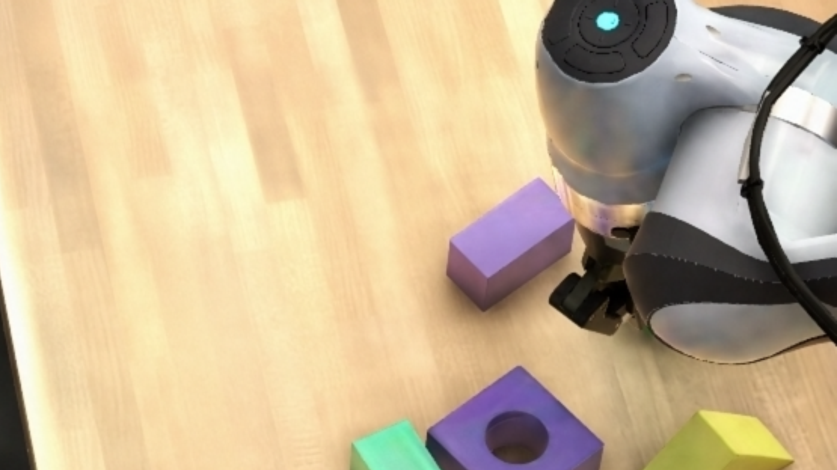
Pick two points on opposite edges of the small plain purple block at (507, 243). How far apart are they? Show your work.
Physical size ≈ 5.3 cm
Edges: (486, 212), (532, 278)
Size in the image = √((532 - 486)² + (278 - 212)²) = 80 px
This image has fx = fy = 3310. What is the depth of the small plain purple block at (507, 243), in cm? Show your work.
Distance from the camera = focal length × physical size / size in the image = 3310 × 5.3 / 80 = 219.3 cm
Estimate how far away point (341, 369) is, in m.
2.030
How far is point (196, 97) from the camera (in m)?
2.145
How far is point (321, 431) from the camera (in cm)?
200.4
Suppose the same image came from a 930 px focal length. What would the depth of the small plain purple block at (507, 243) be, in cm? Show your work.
Distance from the camera = focal length × physical size / size in the image = 930 × 5.3 / 80 = 61.6 cm
